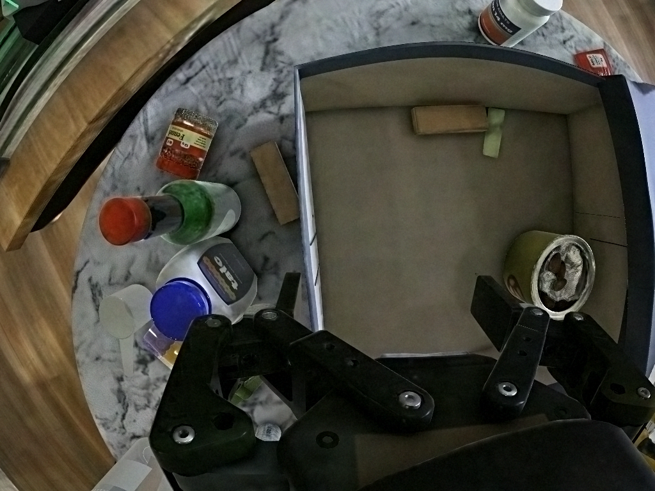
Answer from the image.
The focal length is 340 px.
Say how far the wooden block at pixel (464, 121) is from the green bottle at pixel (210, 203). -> 241 mm
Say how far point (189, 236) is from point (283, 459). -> 186 mm
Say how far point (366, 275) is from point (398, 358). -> 236 mm
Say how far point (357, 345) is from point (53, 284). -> 1386 mm
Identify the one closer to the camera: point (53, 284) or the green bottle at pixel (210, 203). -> the green bottle at pixel (210, 203)
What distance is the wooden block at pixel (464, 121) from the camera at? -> 294 mm
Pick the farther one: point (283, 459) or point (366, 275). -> point (366, 275)
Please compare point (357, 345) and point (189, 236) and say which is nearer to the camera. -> point (189, 236)
